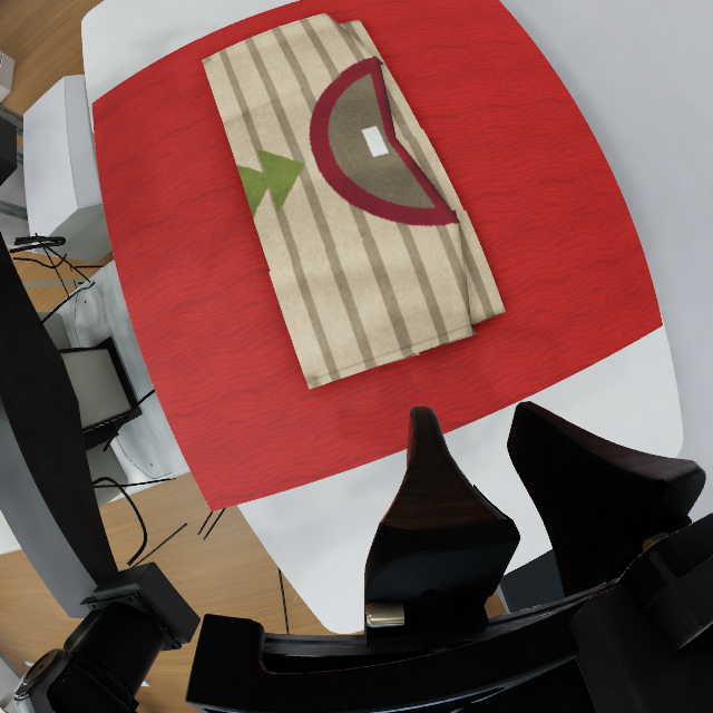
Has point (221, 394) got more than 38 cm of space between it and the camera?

No.

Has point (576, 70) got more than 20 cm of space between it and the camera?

Yes.

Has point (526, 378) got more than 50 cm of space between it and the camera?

No.

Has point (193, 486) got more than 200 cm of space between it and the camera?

No.

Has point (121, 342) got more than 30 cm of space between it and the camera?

Yes.

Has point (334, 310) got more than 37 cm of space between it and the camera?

No.

